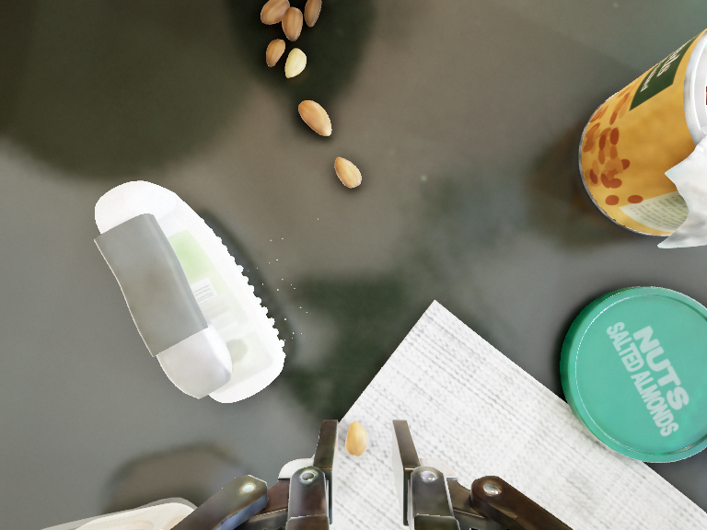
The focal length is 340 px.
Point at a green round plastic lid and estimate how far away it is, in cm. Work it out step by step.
Pixel: (653, 362)
Edges: (633, 287), (633, 459)
Apparent span = 459 − 287 = 172 px
Physical span ≈ 8.6 cm
Depth = focal length × physical span / apparent span = 340 × 8.6 / 172 = 17.0 cm
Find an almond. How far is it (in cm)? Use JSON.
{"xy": [275, 8], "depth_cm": 18.2}
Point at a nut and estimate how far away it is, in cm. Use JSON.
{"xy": [361, 442], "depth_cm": 16.8}
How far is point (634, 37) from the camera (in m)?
0.19
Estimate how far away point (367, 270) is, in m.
0.18
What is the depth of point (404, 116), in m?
0.19
